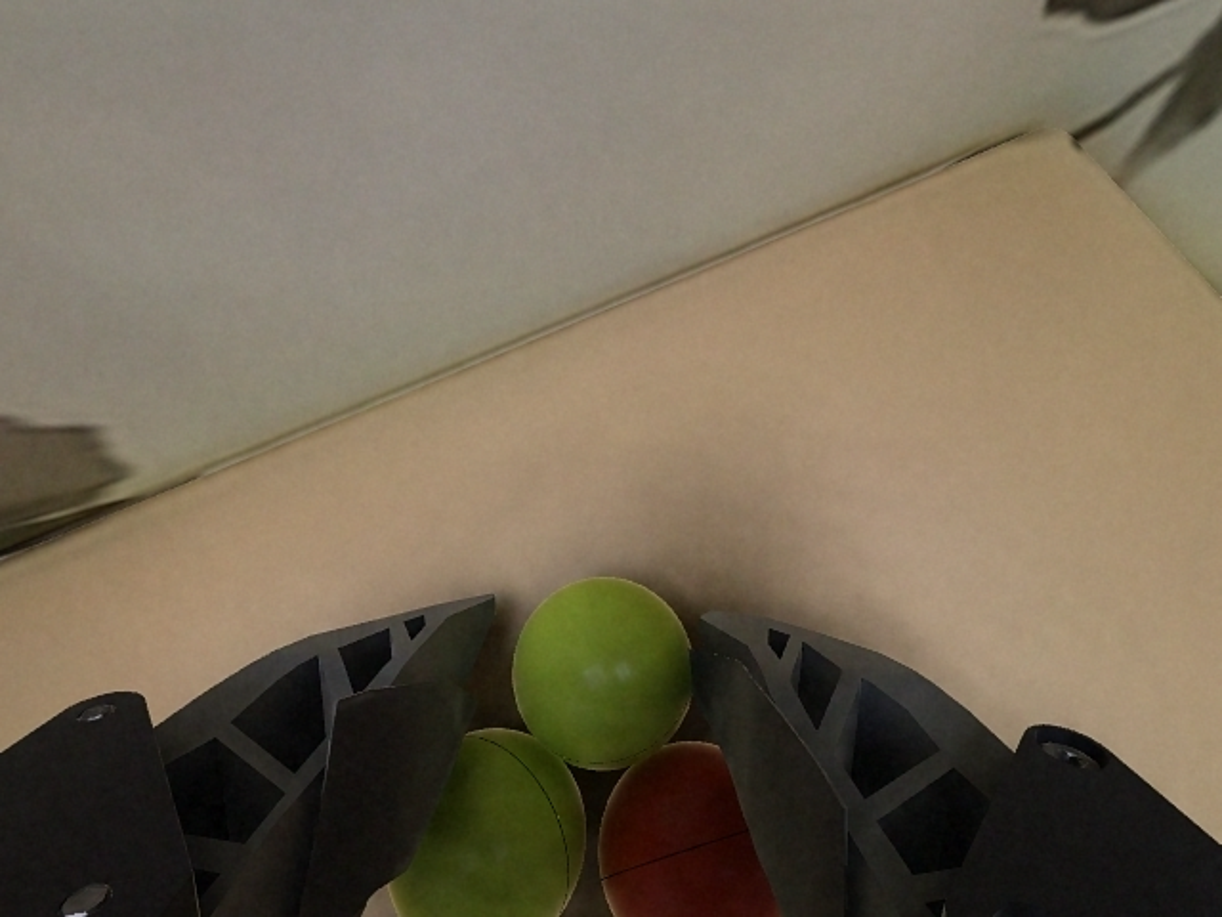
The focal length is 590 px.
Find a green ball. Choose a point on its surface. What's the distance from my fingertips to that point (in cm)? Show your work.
Where the fingertips would meet: pixel (593, 642), depth ≈ 11.8 cm
Green ball: pixel (619, 709), depth ≈ 9.5 cm
Forward = object depth - fingertip depth = 9.5 - 11.8 = -2.3 cm
Right of the fingertips ≈ 0.5 cm
Down from the fingertips ≈ 0.4 cm
Distance = sqrt(forward^2 + right^2 + down^2) = sqrt((-2.3)^2 + 0.5^2 + 0.4^2) = 2.4 cm
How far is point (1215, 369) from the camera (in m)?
0.152
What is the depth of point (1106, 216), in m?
0.166
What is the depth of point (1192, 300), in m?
0.158
